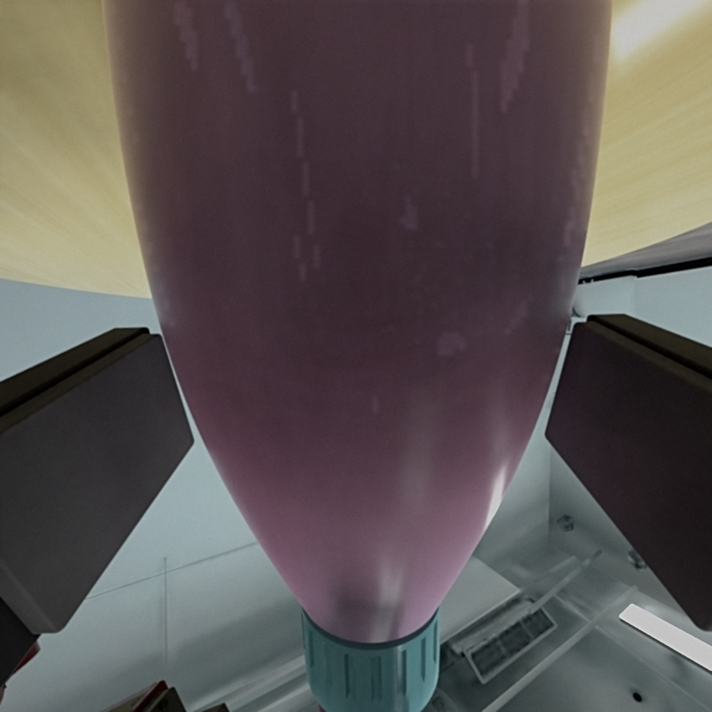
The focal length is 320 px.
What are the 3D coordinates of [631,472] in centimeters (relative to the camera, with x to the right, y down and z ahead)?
(4.1, 1.7, 4.7)

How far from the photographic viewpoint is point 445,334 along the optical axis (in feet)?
0.104

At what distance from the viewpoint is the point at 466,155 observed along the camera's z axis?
2.9 cm

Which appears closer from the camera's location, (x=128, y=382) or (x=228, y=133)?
(x=228, y=133)

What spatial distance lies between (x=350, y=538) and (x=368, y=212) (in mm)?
37

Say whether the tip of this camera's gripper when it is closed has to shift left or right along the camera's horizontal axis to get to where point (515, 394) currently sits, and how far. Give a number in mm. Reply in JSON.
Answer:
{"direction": "right", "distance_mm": 17}

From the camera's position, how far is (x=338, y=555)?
0.137 ft

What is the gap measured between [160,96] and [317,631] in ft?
0.261

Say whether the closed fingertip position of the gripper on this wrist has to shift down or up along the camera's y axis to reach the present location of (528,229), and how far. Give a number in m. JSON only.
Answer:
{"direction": "up", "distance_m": 0.019}

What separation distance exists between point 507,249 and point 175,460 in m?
0.069

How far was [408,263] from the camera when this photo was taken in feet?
0.097

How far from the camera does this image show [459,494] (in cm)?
4.0

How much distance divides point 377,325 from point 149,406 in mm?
49

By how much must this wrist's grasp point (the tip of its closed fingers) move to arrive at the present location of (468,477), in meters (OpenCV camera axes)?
(0.012, 0.008, -0.027)

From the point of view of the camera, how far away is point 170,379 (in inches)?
2.50

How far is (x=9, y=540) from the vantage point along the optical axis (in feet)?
0.113

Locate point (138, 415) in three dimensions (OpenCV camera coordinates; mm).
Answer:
(-37, 10, 54)

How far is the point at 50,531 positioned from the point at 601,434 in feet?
0.261

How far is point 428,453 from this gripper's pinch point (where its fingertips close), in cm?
3.1

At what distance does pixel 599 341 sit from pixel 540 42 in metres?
0.042

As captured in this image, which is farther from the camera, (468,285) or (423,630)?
(423,630)

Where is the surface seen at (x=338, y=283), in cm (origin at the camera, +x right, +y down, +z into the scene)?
(-0.2, -0.7, 3.0)

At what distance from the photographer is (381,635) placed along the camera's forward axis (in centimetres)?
5.1

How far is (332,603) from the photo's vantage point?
48 millimetres
